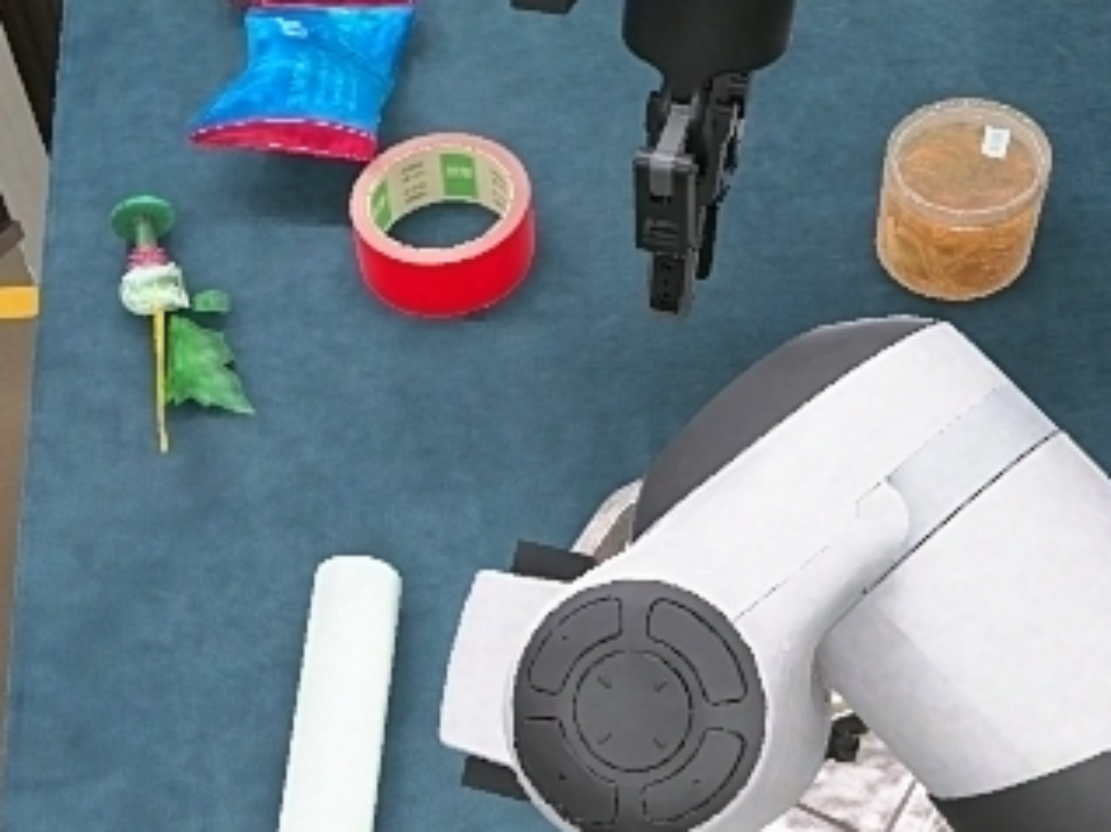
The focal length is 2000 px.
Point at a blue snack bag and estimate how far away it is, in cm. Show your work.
Position in the image: (337, 43)
Edge pixels: (248, 47), (390, 88)
Span in the image = sqrt((390 - 248)^2 + (88 - 47)^2) = 148 px
True span ≈ 8.9 cm
Depth = focal length * true span / span in the image = 2000 * 8.9 / 148 = 120.3 cm
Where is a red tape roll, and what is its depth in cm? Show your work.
Position in the image: (441, 159)
Edge pixels: (435, 133), (449, 314)
Span in the image = sqrt((449 - 435)^2 + (314 - 133)^2) = 182 px
True span ≈ 10.7 cm
Depth = focal length * true span / span in the image = 2000 * 10.7 / 182 = 117.6 cm
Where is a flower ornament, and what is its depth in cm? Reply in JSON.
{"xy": [151, 218], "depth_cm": 117.3}
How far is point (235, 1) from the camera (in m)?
1.269
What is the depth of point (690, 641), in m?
0.516
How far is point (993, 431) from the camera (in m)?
0.540
